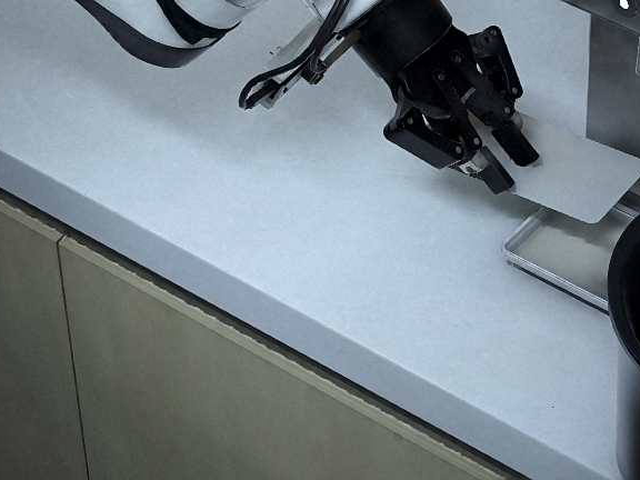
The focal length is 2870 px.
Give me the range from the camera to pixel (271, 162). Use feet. 7.5 feet.
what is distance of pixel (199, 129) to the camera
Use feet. 7.7 feet.
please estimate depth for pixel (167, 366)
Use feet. 7.8 feet.
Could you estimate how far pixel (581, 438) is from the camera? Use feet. 6.8 feet.
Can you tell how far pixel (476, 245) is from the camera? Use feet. 7.3 feet.
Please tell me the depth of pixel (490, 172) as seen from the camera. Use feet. 7.1 feet.
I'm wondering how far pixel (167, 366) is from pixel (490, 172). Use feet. 1.2 feet.
